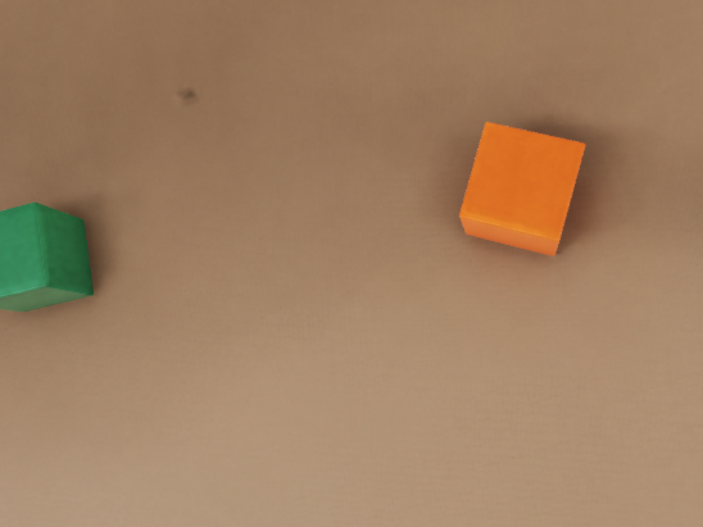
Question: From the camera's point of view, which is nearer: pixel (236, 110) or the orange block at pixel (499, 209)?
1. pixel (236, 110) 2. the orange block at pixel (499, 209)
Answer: 2

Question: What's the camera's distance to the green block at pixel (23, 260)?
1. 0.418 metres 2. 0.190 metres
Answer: 1

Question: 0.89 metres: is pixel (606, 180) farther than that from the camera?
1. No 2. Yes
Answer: 1

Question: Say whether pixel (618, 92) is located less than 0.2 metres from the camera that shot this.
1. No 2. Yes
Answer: 1

